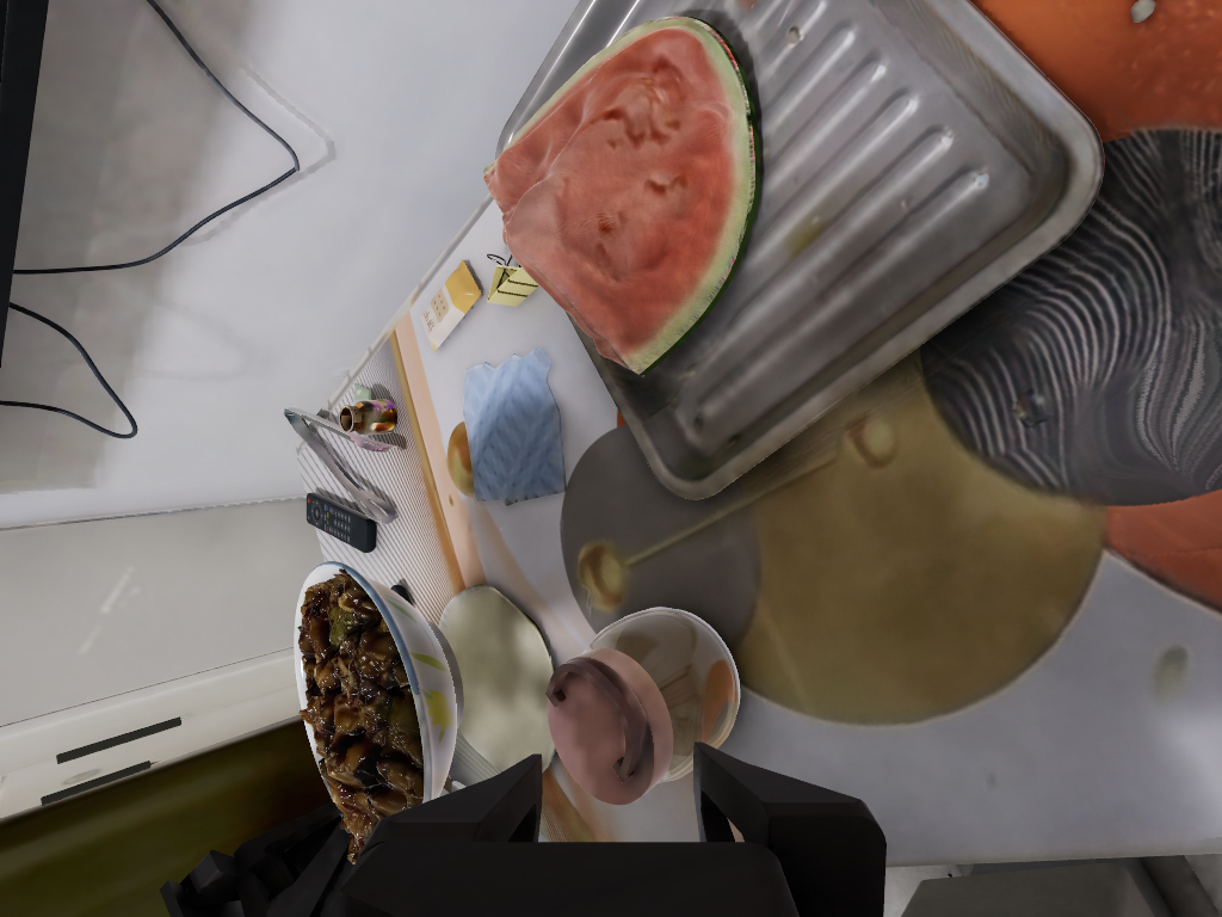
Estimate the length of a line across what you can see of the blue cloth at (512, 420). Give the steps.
True size ~ 12.8 cm
Edge pixels: (504, 362), (524, 500)
Size in pixels = sqrt((524 - 504)**2 + (500 - 362)**2) = 139 px
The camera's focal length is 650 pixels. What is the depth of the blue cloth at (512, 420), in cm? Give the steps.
Distance from the camera = focal length * true size / size in pixels = 650 * 12.8 / 139 = 59.9 cm
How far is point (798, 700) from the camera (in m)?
0.423
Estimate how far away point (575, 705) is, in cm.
41.7
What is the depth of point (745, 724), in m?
0.452
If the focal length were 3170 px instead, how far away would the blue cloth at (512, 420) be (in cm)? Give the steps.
Distance from the camera = focal length * true size / size in pixels = 3170 * 12.8 / 139 = 291.9 cm
